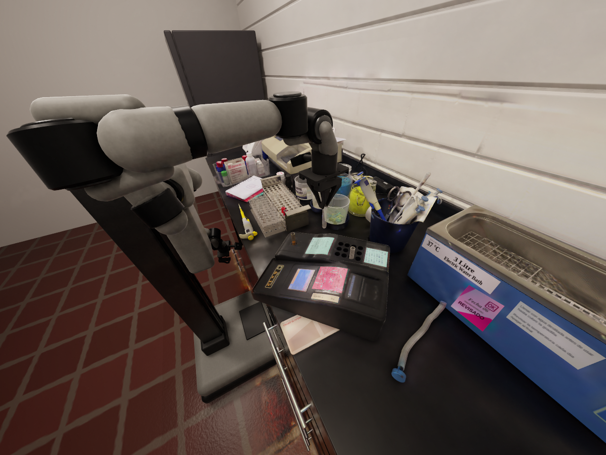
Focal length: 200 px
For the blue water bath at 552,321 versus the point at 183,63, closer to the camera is the blue water bath at 552,321.
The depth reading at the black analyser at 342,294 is 17.5 inches.
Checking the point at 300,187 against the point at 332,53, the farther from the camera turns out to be the point at 332,53.
